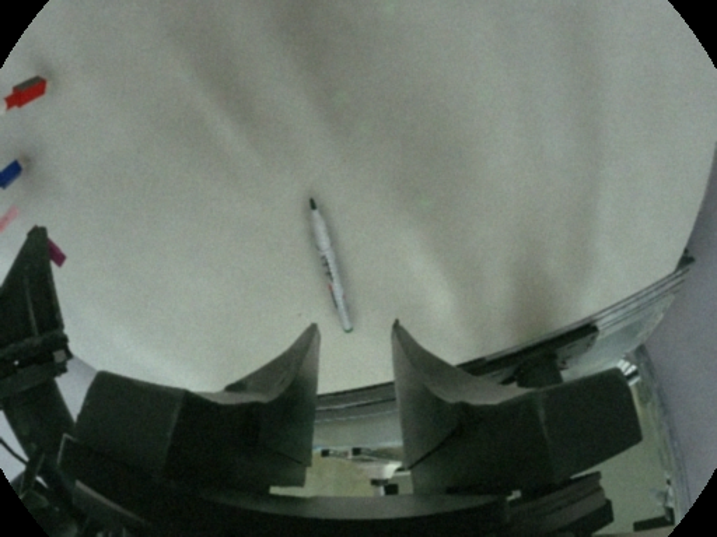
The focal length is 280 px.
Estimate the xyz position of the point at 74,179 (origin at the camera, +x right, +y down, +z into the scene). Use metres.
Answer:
(-0.218, -0.068, 0.131)

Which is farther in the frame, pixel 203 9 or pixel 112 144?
pixel 112 144

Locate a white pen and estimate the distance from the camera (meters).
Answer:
(343, 308), 0.222 meters

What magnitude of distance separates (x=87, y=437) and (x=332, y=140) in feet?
0.49

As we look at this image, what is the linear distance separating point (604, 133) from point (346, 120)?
165mm

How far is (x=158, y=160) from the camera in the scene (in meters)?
0.13

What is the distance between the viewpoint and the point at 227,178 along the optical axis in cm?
14.9

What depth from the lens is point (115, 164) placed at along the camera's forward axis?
0.427 ft

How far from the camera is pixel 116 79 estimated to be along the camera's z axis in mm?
92

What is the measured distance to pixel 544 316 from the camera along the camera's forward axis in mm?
262

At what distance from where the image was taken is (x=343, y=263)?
0.20 m

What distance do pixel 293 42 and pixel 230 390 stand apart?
0.14 metres

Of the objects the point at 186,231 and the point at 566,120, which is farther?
the point at 186,231

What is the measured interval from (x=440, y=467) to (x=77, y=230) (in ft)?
1.01

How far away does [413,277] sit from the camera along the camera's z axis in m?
0.21

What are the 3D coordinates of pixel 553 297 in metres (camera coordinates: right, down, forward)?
(0.197, 0.029, 0.237)

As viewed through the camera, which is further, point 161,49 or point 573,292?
point 573,292

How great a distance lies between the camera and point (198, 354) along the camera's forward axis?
31.4 cm
